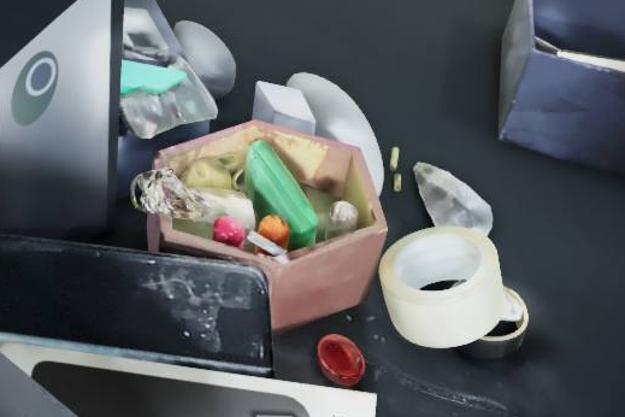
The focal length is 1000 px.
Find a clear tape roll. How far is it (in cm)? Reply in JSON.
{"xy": [478, 259], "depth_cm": 50.1}
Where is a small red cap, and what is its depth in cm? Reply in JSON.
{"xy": [332, 362], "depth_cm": 47.5}
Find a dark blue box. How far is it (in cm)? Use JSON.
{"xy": [587, 128], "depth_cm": 63.2}
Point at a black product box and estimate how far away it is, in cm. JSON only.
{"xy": [21, 72], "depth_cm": 42.6}
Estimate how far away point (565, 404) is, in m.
0.48
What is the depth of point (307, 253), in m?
0.45
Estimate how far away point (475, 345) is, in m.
0.49
